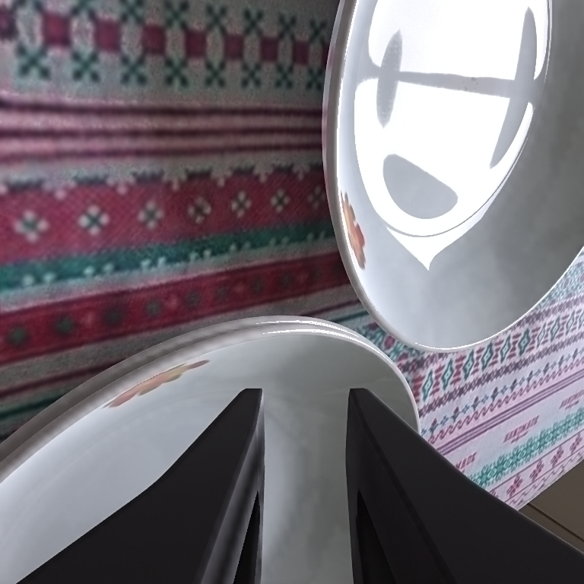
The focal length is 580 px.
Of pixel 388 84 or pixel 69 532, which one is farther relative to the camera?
pixel 388 84

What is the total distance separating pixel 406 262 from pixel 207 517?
0.173m

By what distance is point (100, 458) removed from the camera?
6.13 inches

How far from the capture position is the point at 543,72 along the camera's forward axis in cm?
23.2

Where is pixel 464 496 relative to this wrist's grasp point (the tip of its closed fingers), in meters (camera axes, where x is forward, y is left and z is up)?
(-0.040, -0.013, 0.002)

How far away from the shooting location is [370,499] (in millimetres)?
65

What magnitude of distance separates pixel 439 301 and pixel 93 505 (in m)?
0.135

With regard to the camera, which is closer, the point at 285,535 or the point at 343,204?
the point at 343,204

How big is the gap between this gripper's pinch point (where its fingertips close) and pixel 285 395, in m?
0.101

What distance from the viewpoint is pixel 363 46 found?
0.168 meters

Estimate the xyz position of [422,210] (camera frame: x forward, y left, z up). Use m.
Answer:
(0.214, -0.048, 0.030)

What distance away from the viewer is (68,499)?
15.4cm

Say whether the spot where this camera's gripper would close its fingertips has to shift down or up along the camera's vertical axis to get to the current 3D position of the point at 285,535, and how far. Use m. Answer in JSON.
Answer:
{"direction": "down", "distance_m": 0.073}

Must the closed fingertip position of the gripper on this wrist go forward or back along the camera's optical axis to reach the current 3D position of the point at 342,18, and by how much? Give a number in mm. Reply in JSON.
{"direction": "forward", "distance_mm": 36}

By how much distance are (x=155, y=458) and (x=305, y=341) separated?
57mm

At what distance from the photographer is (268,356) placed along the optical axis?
162 mm

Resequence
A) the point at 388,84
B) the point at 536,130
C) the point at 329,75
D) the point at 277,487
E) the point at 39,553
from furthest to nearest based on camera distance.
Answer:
the point at 536,130
the point at 277,487
the point at 388,84
the point at 39,553
the point at 329,75

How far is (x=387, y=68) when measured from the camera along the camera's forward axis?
17.7cm

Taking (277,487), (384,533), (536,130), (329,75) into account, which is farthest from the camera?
(536,130)

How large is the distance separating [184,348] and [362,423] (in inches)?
2.50

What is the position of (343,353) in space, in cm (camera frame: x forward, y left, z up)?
(16.8, -1.5, -1.8)

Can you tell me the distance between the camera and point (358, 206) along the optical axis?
186 mm

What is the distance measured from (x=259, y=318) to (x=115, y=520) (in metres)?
0.096

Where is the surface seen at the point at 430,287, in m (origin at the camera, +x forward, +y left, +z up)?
(0.216, -0.051, 0.002)

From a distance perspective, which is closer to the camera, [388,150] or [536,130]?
[388,150]

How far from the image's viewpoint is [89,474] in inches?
6.11
